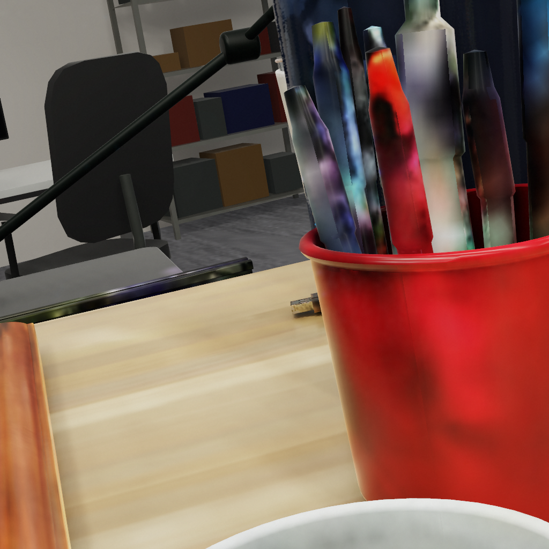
[request] What's the camera depth reading for the pen seen at (503, 219)?
[reply] Its depth is about 32.8 cm.
[request] What's the camera depth reading for the spot at (101, 352)?
[reply] Its depth is about 54.2 cm.
[request] What's the camera depth reading for the spot at (482, 299)?
[reply] Its depth is about 27.1 cm.
[request] What's the camera depth reading for the spot at (106, 519)?
[reply] Its depth is about 34.8 cm.
[request] What's the camera depth reading for the spot at (327, 518)?
[reply] Its depth is about 19.8 cm.
[request] What's the camera depth reading for the spot at (457, 197)?
[reply] Its depth is about 33.2 cm.
[request] Could you tell me how far apart the pen seen at (503, 219) and the spot at (327, 518) really are?
[reply] Best guess: 15.5 cm.
[request] Which of the spot at (505, 438) and the spot at (383, 530) is at the front, depth-wise?
[reply] The spot at (383, 530) is the nearer one.
